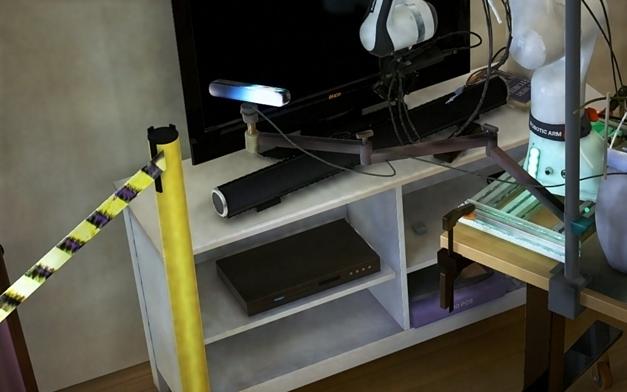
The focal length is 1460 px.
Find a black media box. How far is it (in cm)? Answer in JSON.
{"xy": [255, 283], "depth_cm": 357.0}
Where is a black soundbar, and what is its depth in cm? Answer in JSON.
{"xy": [289, 179], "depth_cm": 339.1}
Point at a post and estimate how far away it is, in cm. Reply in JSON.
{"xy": [182, 296], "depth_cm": 311.6}
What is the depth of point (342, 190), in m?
3.434
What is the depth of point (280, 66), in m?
3.472
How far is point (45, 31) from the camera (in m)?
3.364
